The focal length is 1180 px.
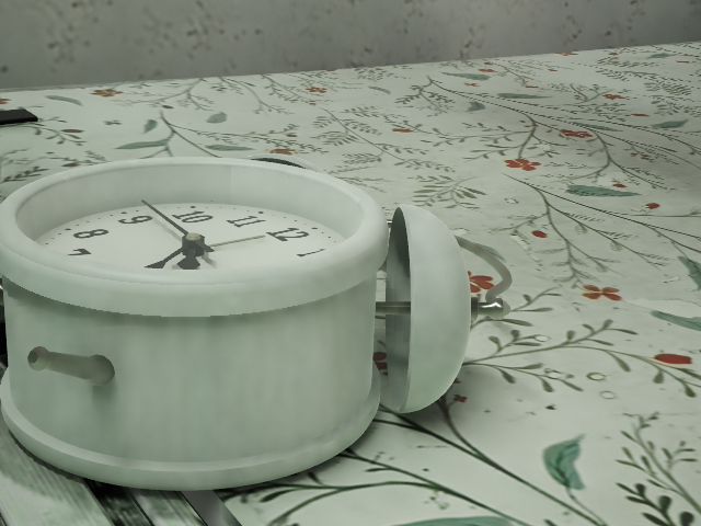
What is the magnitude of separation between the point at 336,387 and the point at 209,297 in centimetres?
4.8

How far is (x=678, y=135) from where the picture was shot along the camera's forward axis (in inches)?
25.02

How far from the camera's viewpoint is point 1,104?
63.8cm

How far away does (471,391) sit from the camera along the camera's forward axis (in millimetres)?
337

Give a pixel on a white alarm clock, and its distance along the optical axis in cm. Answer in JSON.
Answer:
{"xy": [248, 266], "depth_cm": 26.7}

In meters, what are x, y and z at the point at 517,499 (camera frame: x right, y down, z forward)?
(0.040, 0.057, 0.284)

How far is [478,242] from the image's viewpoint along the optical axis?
1.501 ft

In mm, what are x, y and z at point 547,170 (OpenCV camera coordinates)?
(93, -44, 559)

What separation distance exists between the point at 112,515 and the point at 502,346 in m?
0.14

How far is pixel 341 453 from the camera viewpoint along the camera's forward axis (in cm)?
30.2

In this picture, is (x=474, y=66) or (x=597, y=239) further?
(x=474, y=66)

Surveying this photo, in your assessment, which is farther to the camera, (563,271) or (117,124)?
(117,124)

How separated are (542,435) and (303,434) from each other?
6.8 centimetres

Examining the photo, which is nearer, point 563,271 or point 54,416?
point 54,416

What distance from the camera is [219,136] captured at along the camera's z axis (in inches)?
23.35

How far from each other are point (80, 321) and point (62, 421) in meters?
0.03

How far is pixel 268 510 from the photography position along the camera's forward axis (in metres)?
0.28

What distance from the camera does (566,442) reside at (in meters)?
0.31
